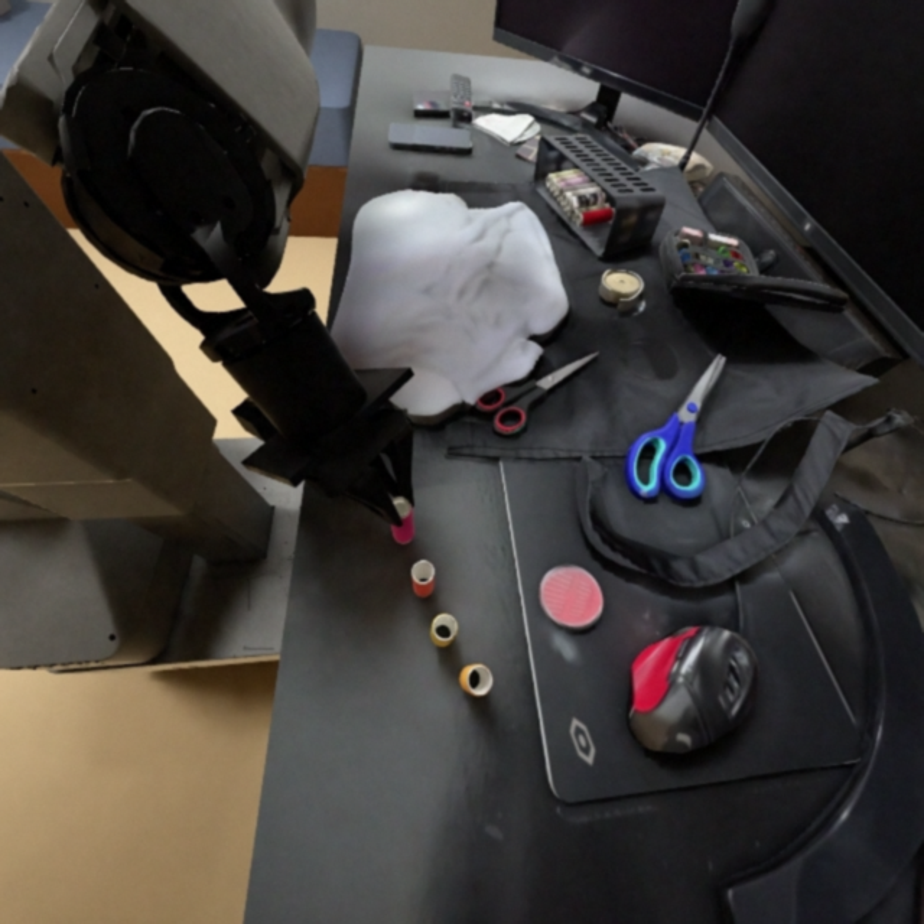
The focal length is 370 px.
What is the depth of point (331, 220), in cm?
171.6
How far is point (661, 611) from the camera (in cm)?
32.8
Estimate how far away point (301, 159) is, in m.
0.196
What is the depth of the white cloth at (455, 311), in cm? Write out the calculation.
True size: about 27.7 cm
Endpoints: (342, 297), (560, 324)
Size in the image = sqrt((560 - 342)^2 + (324 - 297)^2) = 220 px
Distance from the camera = focal length * true size / size in the image = 370 * 27.7 / 220 = 46.6 cm
